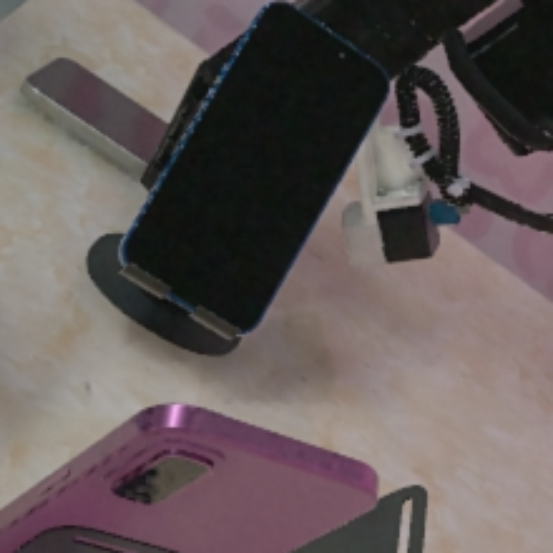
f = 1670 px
Checking the point at (212,549) against the point at (468,375), the farther from the camera turns out to be the point at (468,375).
Along the camera's viewing axis, the point at (529,126) is 840 mm out.
Measured point to point, the point at (365,235) and the point at (378,69) are 123 mm apart.
Measured from the camera, the point at (476,229) sits behind the point at (378,69) by 402 mm.
Along the camera's viewing axis, the point at (526,76) is 836 mm out.
The point at (468,375) and the point at (212,549) sit about 478 mm from each other.
distance from the point at (529,126) to the point at (476,229) is roughly 352 mm
